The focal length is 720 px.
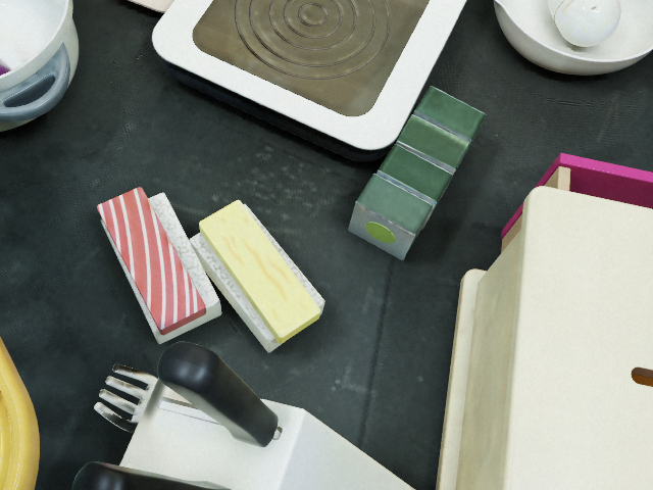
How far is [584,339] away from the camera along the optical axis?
0.281 metres

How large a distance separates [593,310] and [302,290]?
13.8cm

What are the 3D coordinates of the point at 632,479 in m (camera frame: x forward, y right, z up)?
(0.261, 0.111, -0.085)

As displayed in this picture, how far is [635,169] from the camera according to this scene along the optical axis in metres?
0.328

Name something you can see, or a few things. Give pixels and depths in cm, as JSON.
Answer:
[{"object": "yellow block", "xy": [268, 287], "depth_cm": 35.7}, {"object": "toy fork", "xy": [114, 381], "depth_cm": 28.4}, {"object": "green rectangular block", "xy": [438, 142], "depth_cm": 39.7}, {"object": "black handled knife", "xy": [208, 378], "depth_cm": 19.5}]

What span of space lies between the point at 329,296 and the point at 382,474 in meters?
0.128

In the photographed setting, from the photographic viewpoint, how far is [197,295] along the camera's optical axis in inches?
13.89

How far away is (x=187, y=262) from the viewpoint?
0.372 m

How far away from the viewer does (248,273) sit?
35.9cm

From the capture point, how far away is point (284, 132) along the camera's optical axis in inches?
17.07

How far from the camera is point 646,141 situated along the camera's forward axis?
1.493 ft

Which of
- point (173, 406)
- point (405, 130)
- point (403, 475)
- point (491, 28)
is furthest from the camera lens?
point (491, 28)

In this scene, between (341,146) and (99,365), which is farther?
(341,146)

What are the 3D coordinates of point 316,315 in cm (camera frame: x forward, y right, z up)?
(35.5, -0.5, -3.5)

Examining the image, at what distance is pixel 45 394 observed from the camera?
0.361m

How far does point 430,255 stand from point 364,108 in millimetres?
91

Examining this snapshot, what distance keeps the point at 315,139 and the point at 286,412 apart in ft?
0.687

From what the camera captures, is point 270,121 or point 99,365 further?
point 270,121
